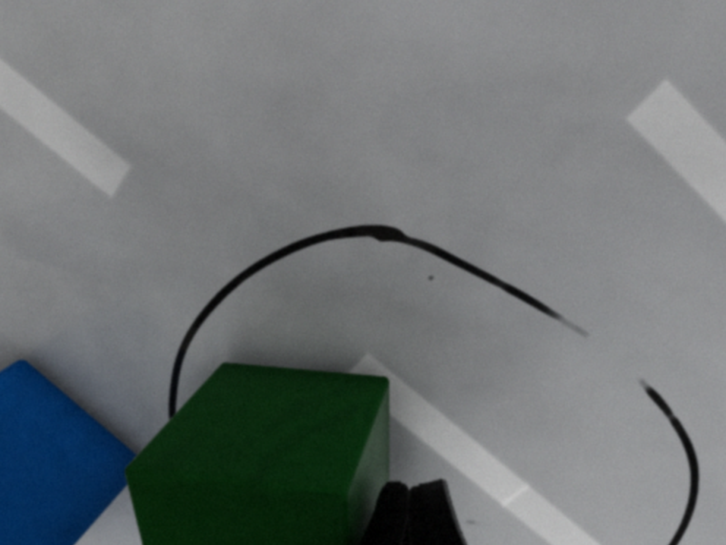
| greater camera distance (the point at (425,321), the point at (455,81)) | the point at (425,321) |
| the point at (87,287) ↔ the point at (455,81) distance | 11.4 cm |
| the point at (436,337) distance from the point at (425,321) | 0.5 cm |
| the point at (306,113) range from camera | 14.2 cm |
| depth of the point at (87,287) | 17.3 cm |
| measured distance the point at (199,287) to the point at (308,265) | 3.2 cm |
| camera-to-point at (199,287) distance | 16.4 cm |
